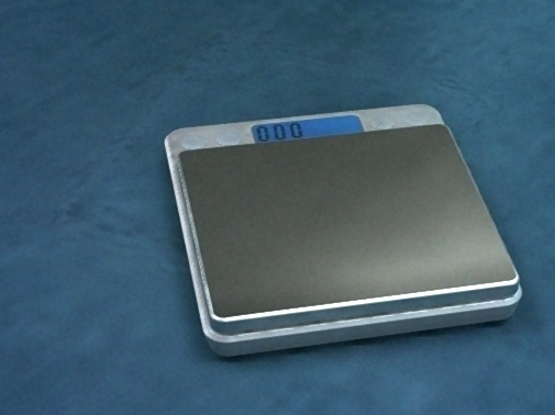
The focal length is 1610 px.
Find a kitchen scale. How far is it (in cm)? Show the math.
Position in the image: (367, 222)
Edges: (185, 245), (485, 204)
Size in pixels = √((485 - 185)² + (245 - 204)²) = 303 px
Actual size ≈ 10.3 cm
Depth = focal length · actual size / size in pixels = 1610 · 10.3 / 303 = 54.7 cm
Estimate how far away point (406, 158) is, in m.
0.57
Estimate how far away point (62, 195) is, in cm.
57.9
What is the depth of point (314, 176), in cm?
56.4
